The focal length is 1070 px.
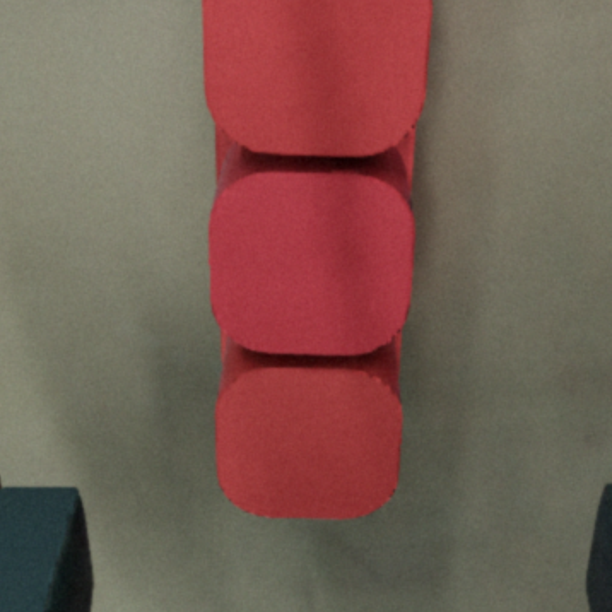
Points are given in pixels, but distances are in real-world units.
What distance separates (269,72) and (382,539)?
0.477 ft

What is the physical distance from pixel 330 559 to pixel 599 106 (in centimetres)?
12.4

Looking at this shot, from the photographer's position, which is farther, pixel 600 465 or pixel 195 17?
pixel 600 465

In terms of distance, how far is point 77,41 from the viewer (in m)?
0.198

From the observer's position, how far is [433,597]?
263 millimetres

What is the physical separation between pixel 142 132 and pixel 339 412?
2.91 inches

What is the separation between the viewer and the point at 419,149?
0.679 ft

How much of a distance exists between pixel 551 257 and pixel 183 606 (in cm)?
12.6

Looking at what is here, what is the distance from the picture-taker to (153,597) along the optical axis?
0.869 feet

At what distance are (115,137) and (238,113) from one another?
0.231ft

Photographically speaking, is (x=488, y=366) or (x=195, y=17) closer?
(x=195, y=17)

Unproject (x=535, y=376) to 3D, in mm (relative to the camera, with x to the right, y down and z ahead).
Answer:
(50, 15, 232)

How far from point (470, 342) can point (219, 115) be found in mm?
102

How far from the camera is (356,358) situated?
165 mm

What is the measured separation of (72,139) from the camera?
8.16 inches

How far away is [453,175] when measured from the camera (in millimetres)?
209

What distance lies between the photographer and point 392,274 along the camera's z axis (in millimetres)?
154

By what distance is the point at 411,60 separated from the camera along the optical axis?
139 mm

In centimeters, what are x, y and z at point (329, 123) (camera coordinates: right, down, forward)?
(0.3, -2.4, 14.3)

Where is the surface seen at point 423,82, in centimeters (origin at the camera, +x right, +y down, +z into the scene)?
(1.5, -2.9, 14.0)
